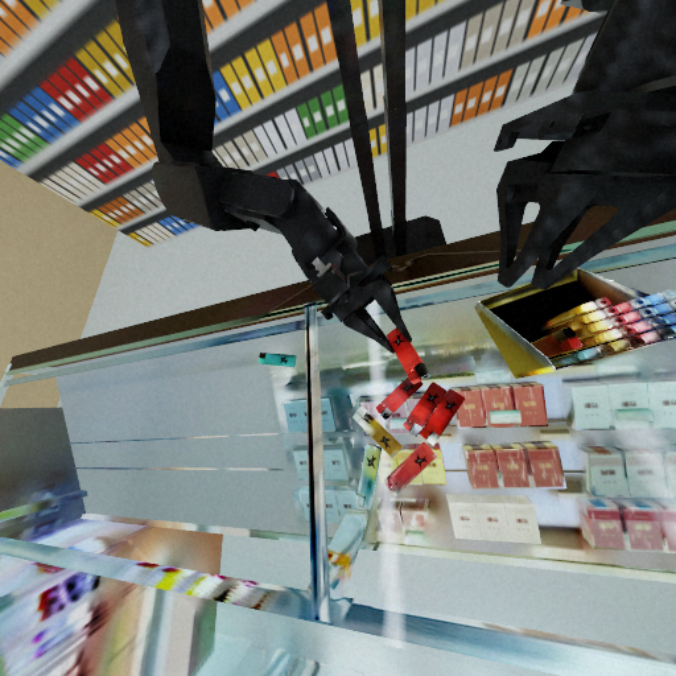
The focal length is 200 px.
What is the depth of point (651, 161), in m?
0.10
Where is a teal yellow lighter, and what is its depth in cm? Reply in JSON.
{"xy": [363, 491], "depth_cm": 28.9}
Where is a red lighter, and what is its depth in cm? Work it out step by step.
Position in the image: (450, 399)
Endpoints: (426, 439), (457, 393)
Size in the image = sqrt((457 - 426)^2 + (439 - 393)^2) = 55 px
Actual size: about 7.8 cm
Distance = focal length * actual size / size in the image = 200 * 7.8 / 55 = 28.4 cm
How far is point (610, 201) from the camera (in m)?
0.13
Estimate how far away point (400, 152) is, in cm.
58.2
